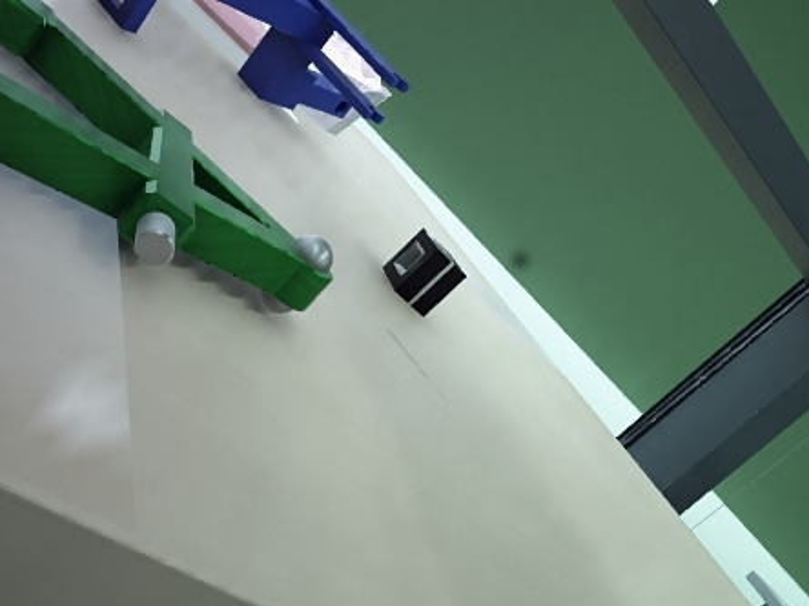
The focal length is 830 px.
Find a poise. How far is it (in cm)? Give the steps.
Location: (418, 286)
Edges: (400, 296), (446, 250)
Apparent span = sqrt((446 - 400)^2 + (296 - 250)^2) = 65 px
Real span ≈ 2.1 cm
Distance from the camera = focal length * real span / apparent span = 830 * 2.1 / 65 = 26.8 cm
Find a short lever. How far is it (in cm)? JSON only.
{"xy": [214, 213], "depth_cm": 12.3}
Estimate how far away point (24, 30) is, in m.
0.14
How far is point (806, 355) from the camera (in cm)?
154.3
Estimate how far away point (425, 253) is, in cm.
27.3
